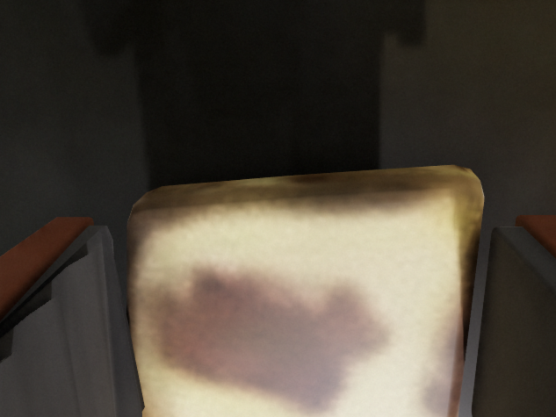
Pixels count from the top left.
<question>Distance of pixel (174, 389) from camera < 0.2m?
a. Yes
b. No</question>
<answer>a.</answer>
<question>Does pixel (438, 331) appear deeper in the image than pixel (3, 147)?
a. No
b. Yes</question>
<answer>a.</answer>
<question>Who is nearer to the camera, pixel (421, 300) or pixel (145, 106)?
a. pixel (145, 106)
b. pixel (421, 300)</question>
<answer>b.</answer>
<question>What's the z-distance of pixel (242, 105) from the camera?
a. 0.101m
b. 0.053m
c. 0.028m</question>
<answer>a.</answer>
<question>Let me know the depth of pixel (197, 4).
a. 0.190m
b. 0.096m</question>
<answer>b.</answer>
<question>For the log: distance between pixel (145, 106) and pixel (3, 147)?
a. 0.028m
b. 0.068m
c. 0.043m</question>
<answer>a.</answer>
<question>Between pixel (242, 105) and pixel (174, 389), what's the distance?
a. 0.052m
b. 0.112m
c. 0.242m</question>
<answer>a.</answer>
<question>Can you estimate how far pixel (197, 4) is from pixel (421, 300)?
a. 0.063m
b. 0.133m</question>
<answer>a.</answer>
